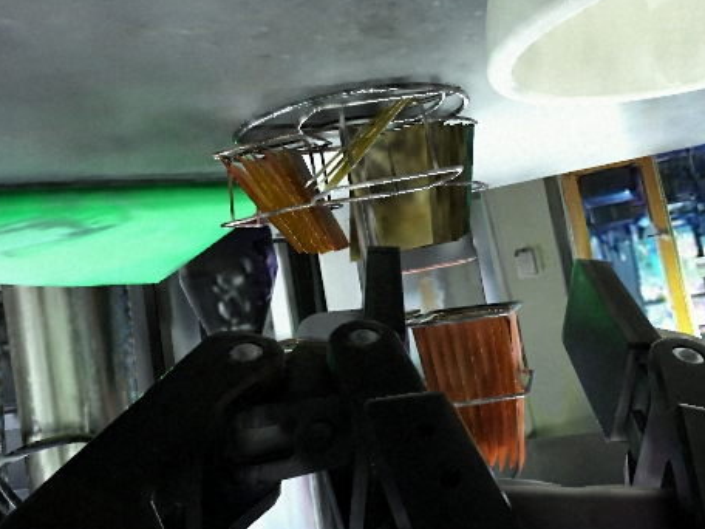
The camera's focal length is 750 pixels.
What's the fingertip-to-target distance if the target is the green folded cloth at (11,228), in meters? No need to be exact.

~0.42m

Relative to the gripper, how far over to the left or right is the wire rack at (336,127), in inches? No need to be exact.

Left: 2in

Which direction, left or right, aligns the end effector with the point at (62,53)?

Left

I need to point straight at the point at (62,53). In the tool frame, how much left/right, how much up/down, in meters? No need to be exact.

Left: 0.14m, up: 0.03m

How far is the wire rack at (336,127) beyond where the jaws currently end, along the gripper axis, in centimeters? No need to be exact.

~26cm

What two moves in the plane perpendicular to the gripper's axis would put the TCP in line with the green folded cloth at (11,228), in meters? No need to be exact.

Left: 0.26m, down: 0.11m

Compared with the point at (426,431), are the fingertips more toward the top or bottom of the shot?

Top

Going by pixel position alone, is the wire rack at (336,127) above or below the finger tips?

Above

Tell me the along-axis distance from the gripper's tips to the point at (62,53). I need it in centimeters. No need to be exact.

~13cm

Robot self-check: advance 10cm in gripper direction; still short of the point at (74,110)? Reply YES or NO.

YES

